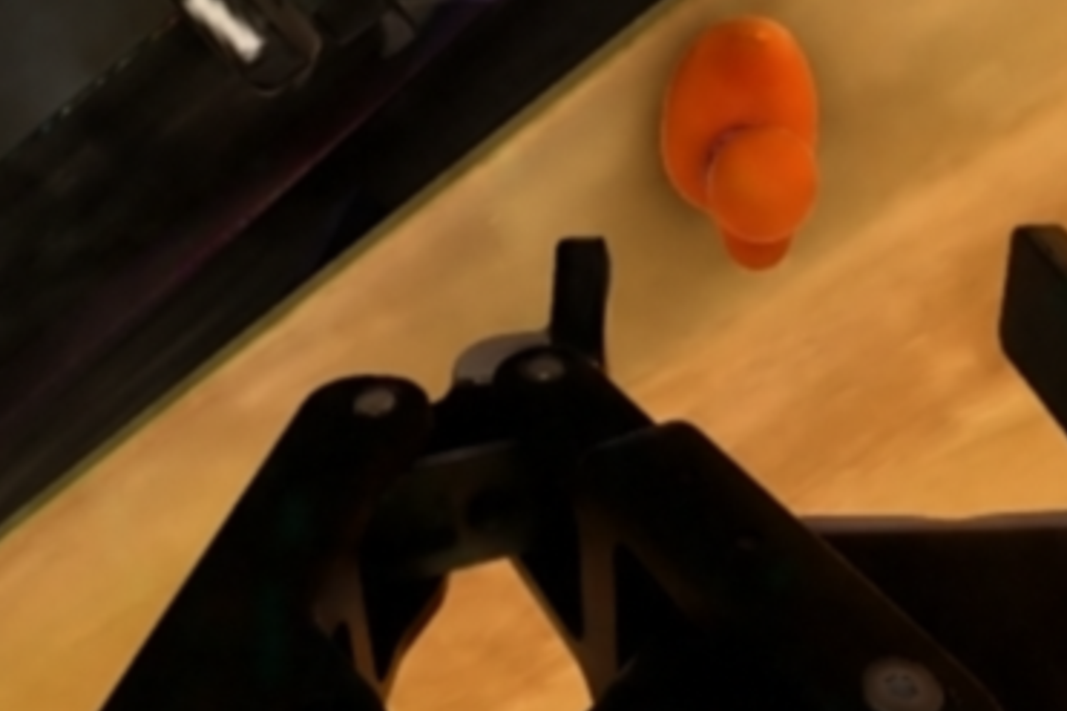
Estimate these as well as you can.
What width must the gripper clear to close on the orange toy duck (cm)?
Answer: 4cm
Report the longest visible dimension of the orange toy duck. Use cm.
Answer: 5cm
